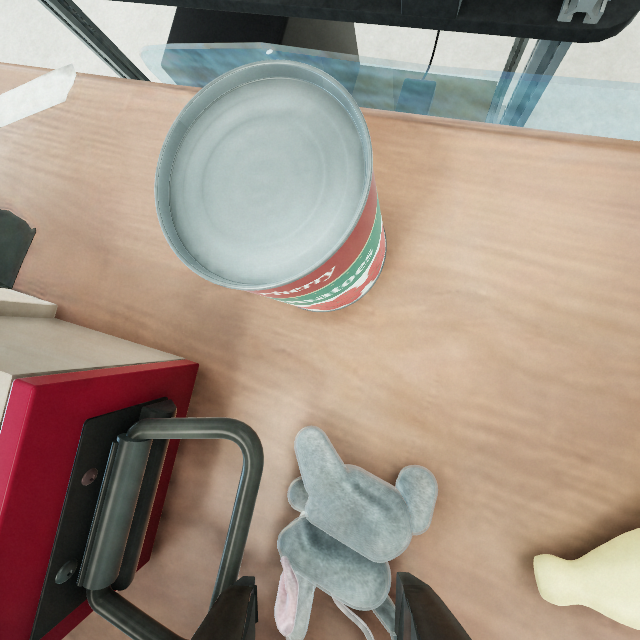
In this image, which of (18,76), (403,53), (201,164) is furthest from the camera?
(403,53)

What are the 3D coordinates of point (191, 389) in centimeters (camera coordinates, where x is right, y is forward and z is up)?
(-6.9, 17.9, -3.7)

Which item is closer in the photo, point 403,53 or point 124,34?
point 403,53

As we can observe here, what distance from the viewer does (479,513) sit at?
14.6 cm

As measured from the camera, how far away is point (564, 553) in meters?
0.14

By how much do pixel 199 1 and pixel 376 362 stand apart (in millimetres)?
282

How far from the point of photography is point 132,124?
201 millimetres

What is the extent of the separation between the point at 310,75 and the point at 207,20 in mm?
468

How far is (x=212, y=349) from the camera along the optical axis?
181mm

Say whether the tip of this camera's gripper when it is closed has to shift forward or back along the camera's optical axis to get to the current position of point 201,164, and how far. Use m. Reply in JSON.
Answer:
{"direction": "back", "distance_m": 0.024}

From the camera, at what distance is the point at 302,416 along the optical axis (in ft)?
0.55

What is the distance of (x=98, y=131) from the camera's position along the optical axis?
20.7 centimetres

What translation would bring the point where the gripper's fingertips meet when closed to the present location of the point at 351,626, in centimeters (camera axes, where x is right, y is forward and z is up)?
(1.2, 3.3, -3.9)

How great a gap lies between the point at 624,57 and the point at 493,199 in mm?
960

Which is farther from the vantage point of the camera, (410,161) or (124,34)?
(124,34)

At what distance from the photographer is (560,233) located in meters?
0.14

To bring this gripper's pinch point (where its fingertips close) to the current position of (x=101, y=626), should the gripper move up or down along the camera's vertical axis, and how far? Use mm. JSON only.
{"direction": "down", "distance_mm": 69}

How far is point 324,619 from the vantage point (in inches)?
6.27

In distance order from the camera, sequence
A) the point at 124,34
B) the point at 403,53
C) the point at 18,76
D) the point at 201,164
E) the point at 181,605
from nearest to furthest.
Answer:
the point at 201,164
the point at 181,605
the point at 18,76
the point at 403,53
the point at 124,34

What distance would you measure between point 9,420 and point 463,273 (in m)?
0.17

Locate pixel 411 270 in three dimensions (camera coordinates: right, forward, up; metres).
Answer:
(0.043, 0.158, 0.023)

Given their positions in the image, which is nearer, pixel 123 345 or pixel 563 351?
pixel 563 351

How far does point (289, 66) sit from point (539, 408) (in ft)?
0.51

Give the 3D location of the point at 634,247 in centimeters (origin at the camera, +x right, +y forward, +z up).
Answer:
(13.0, 13.8, 3.0)

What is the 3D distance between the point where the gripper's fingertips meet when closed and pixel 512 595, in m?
0.08

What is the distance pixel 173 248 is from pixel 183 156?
0.03 metres

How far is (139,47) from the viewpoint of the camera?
1028mm
